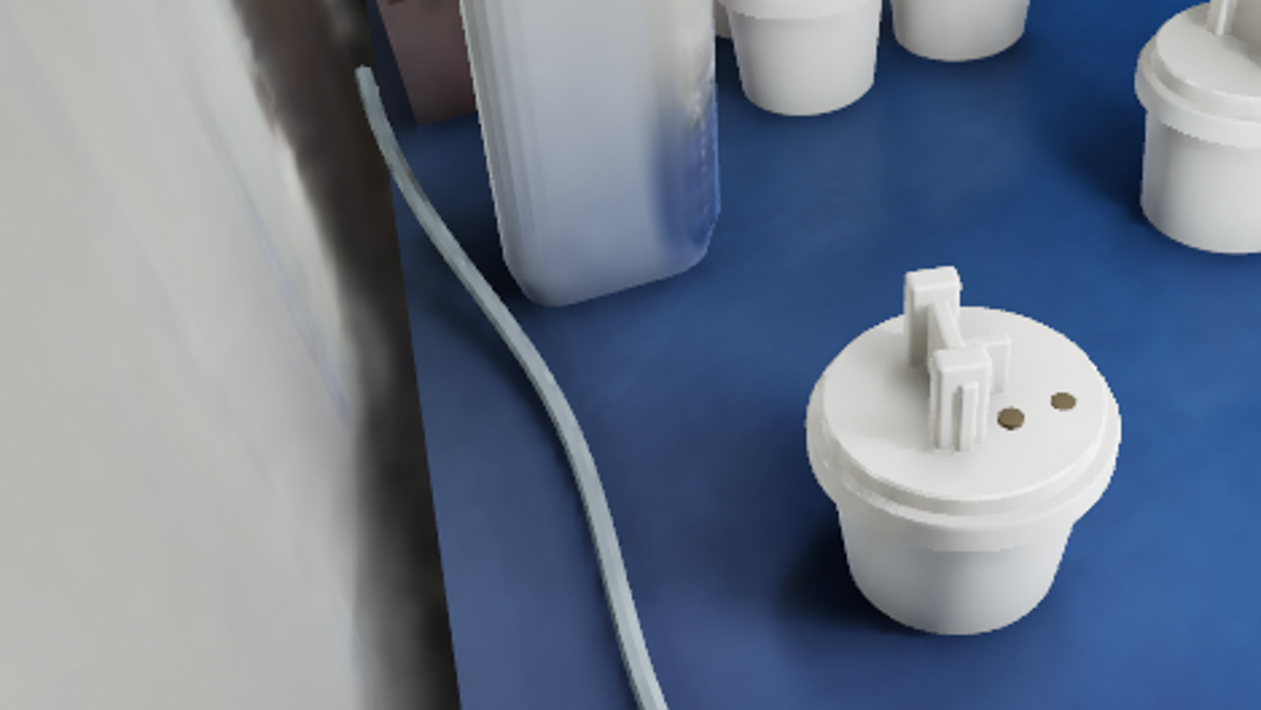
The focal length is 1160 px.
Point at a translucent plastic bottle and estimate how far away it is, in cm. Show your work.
Position in the image: (598, 41)
Edge pixels: (481, 125), (717, 118)
Size in the image = √((717 − 481)² + (125 − 118)²) = 236 px
Actual size ≈ 5.3 cm
Depth = focal length × actual size ÷ size in the image = 1160 × 5.3 ÷ 236 = 26.1 cm
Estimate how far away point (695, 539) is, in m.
0.227
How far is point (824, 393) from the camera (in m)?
0.191
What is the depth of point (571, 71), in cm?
24.3
